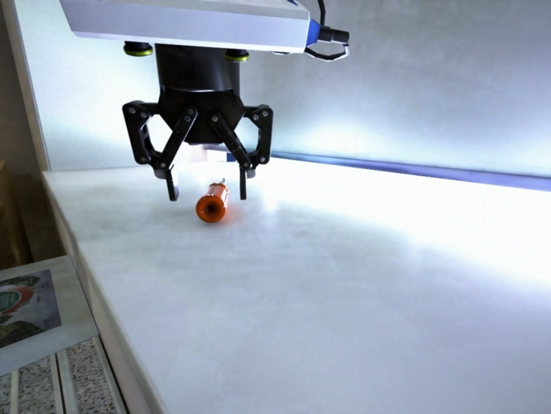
Does the camera see the orange screwdriver at (210, 212) at a greater distance than the surface at (336, 284)? Answer in JSON. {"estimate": true}
I'd like the distance from the camera to the surface at (244, 60). Measure in centimetres. Answer in JSON. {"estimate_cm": 17}
What is the depth value of the surface at (502, 57), in centimetres? Answer in JSON. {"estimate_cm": 28}
Need the farther of the surface at (374, 34) and the surface at (504, 74) from the camera. Answer in JSON. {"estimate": "surface at (374, 34)"}
What depth does the camera see the surface at (89, 321) at, in centimetres? Answer in JSON. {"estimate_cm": 35}
the camera and the surface at (86, 157) less than 130 centimeters apart? Answer in JSON. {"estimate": true}
What is the true 3D distance from the surface at (89, 321) to the orange screwdriver at (210, 212), in centimetres? Answer in JSON. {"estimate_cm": 26}
